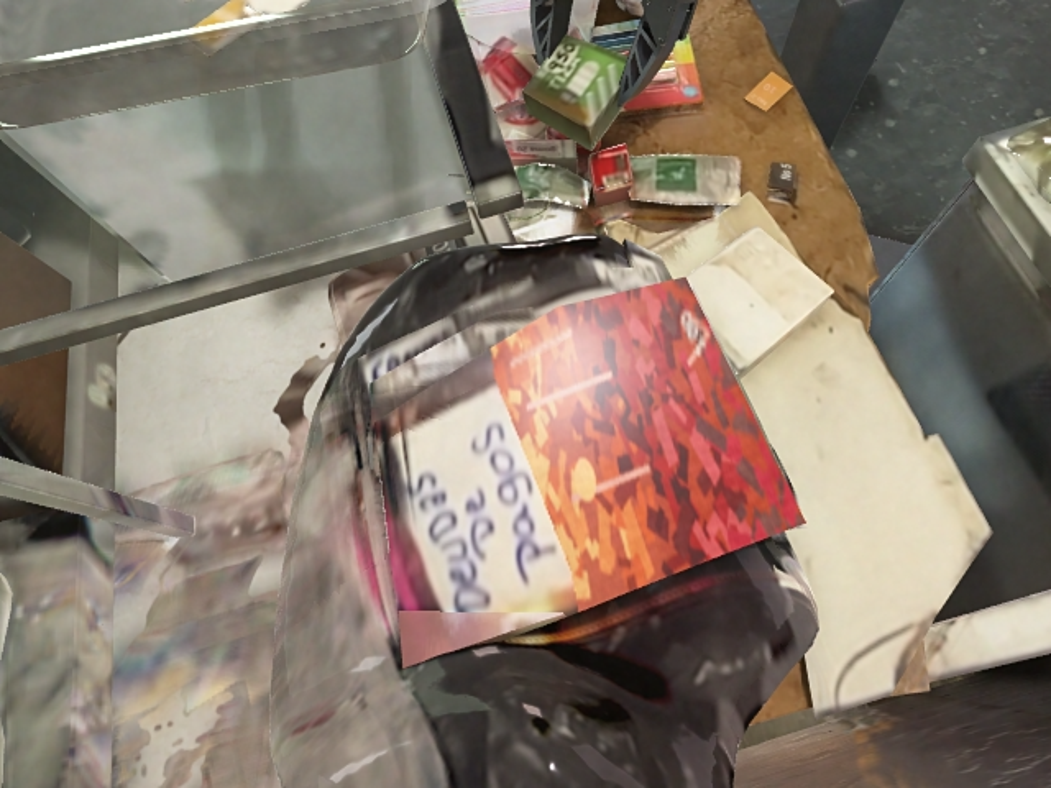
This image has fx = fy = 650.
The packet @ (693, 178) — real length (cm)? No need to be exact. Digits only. 9
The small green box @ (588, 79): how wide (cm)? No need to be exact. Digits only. 7
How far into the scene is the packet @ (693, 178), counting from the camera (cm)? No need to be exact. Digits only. 56
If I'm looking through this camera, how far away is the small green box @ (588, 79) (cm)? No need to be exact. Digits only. 49
